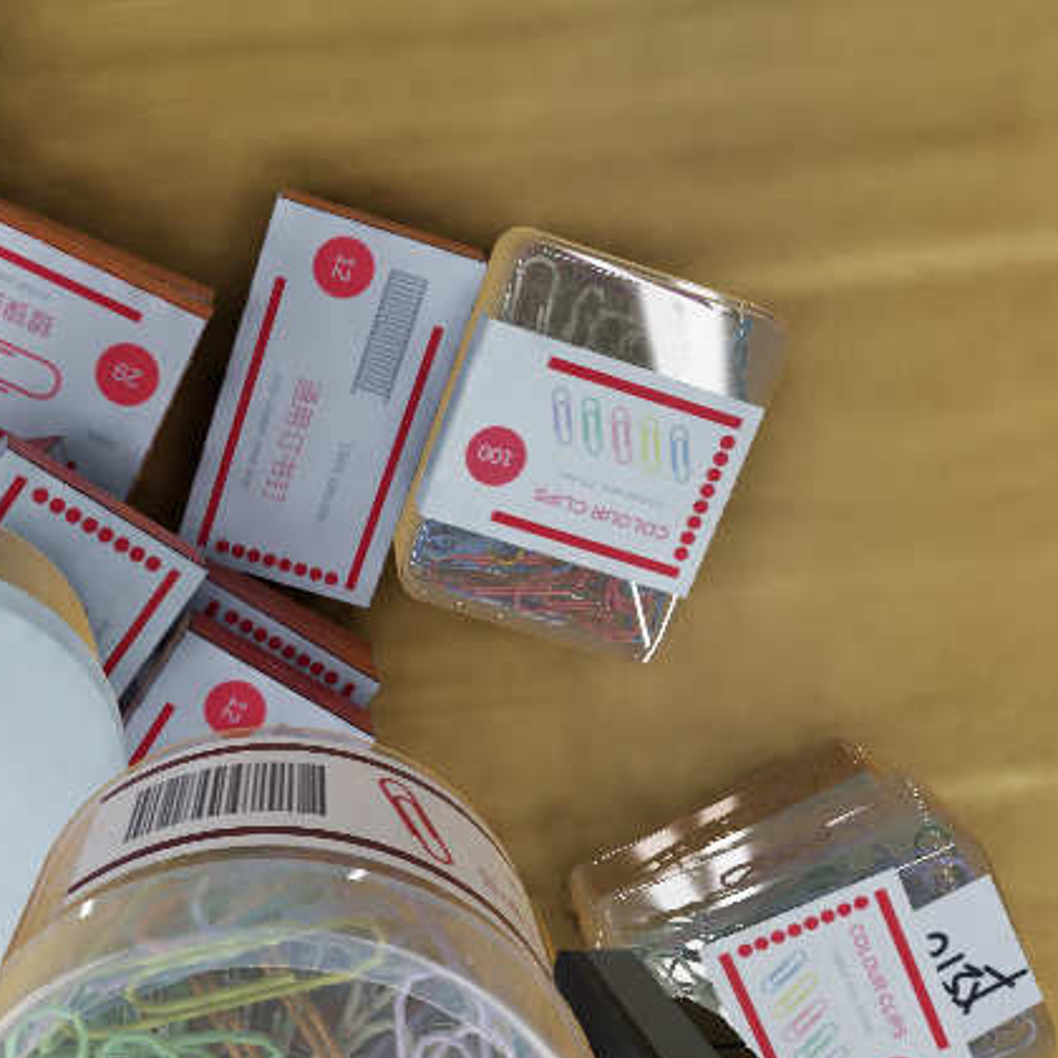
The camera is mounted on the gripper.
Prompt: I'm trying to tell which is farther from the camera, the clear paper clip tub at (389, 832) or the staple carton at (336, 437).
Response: staple carton

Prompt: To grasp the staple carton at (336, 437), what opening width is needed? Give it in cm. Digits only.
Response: 3.8

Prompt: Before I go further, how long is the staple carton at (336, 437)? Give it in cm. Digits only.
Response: 6.9

